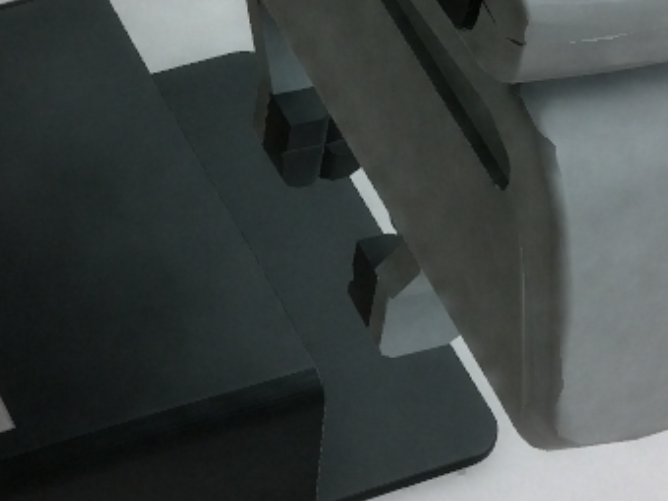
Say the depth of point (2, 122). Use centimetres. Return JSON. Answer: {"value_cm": 80.3}
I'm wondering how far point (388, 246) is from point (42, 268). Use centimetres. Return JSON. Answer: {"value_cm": 8.6}
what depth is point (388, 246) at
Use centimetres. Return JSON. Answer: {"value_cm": 72.3}
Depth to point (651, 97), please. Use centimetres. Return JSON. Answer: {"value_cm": 61.2}
